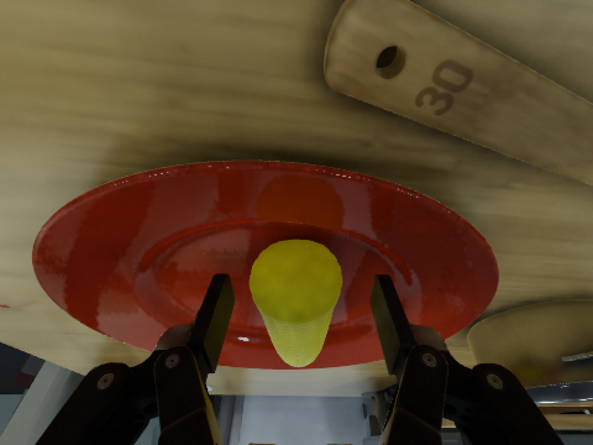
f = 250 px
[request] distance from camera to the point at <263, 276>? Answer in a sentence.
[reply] Looking through the camera, the point at <263, 276> is about 4.5 inches away.
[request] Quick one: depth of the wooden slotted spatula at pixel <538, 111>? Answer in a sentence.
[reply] The camera is separated from the wooden slotted spatula at pixel <538, 111> by 2.9 inches.
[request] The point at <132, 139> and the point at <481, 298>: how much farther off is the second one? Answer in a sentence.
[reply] The point at <481, 298> is more remote from the camera than the point at <132, 139> by 1.7 inches.
